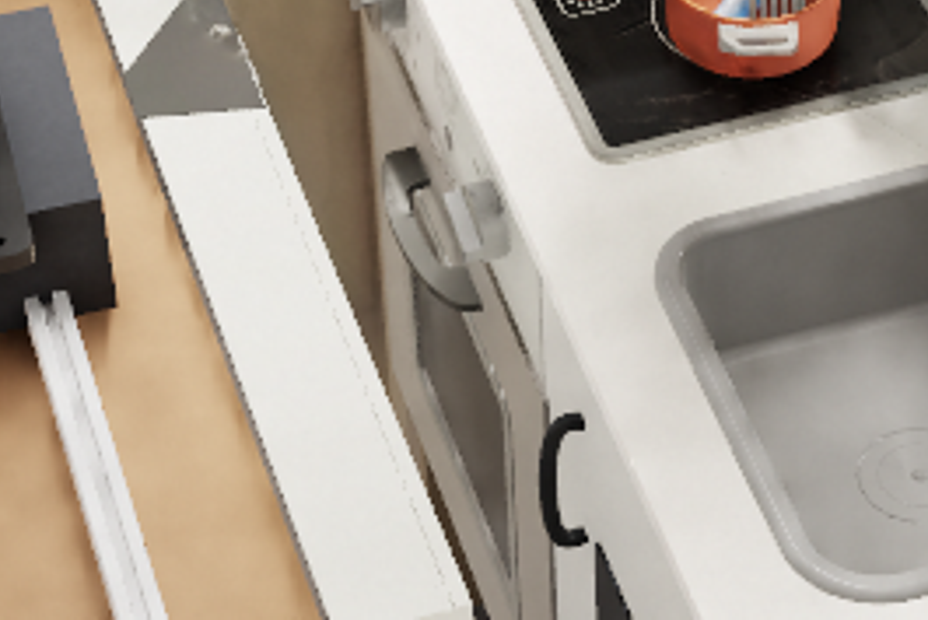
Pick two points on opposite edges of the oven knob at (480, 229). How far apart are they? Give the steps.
Actual size ≈ 3.7 cm
Endpoints: (465, 184), (490, 259)
Apparent size = √((490 - 465)² + (259 - 184)²) = 79 px
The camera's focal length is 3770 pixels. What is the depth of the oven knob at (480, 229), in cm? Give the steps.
Depth = focal length · actual size / apparent size = 3770 · 3.7 / 79 = 176.6 cm
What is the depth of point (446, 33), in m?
1.802
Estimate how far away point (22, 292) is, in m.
1.739
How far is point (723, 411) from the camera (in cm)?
160.7
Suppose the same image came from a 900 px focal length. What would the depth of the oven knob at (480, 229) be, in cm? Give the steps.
Depth = focal length · actual size / apparent size = 900 · 3.7 / 79 = 42.2 cm
